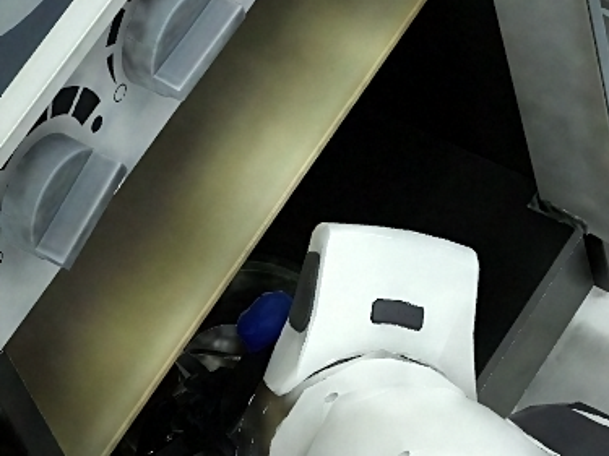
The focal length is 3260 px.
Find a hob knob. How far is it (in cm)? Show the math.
Pixel: (49, 205)
Edges: (27, 253), (84, 144)
Size in the image = sqrt((84 - 27)**2 + (253 - 144)**2) = 123 px
Real size ~ 3.9 cm
Distance = focal length * real size / size in the image = 3260 * 3.9 / 123 = 103.4 cm
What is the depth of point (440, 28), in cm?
140.2
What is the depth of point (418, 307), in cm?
123.3
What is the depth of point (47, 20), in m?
1.012
